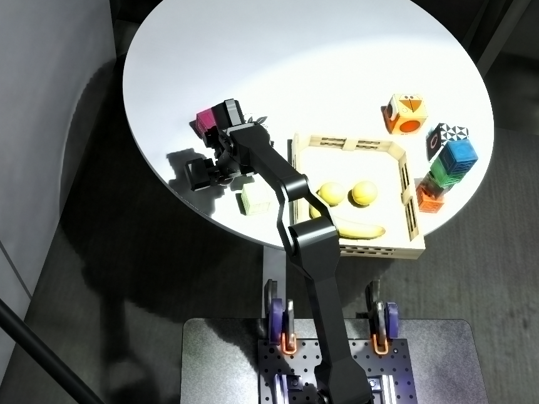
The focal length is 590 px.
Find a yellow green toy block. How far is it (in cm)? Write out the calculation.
Position in the image: (260, 200)
Edge pixels: (254, 182), (259, 213)
Apparent span = √((259 − 254)² + (213 − 182)²) = 31 px
True span ≈ 7.2 cm
Distance = focal length × true span / apparent span = 590 × 7.2 / 31 = 137.0 cm
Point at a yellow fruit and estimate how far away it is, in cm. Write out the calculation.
Position in the image: (335, 189)
Edge pixels: (324, 183), (341, 201)
Apparent span = √((341 − 324)² + (201 − 183)²) = 25 px
True span ≈ 5.6 cm
Distance = focal length × true span / apparent span = 590 × 5.6 / 25 = 132.2 cm
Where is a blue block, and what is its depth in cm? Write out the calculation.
Position in the image: (452, 162)
Edge pixels: (442, 164), (473, 149)
Apparent span = √((473 − 442)² + (164 − 149)²) = 34 px
True span ≈ 7.2 cm
Distance = focal length × true span / apparent span = 590 × 7.2 / 34 = 124.9 cm
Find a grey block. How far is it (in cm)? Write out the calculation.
Position in the image: (427, 184)
Edge pixels: (423, 178), (446, 193)
Apparent span = √((446 − 423)² + (193 − 178)²) = 27 px
True span ≈ 6.4 cm
Distance = focal length × true span / apparent span = 590 × 6.4 / 27 = 139.9 cm
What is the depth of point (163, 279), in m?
1.934
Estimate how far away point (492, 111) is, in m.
2.470
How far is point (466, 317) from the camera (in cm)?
203.4
